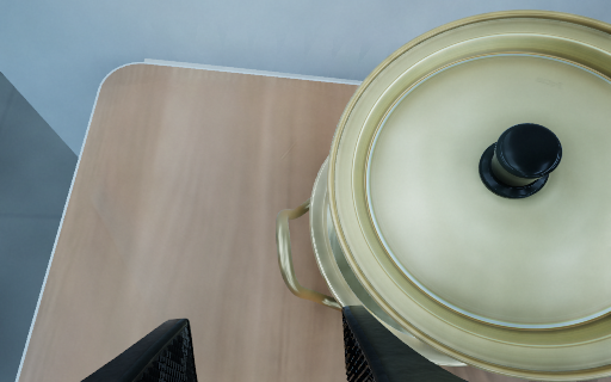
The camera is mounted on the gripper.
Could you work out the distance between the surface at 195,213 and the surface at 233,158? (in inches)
2.2 inches

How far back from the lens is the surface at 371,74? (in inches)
7.9 inches

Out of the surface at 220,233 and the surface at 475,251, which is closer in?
the surface at 475,251

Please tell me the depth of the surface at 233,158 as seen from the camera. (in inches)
12.9 inches

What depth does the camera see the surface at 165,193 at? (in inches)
12.2 inches

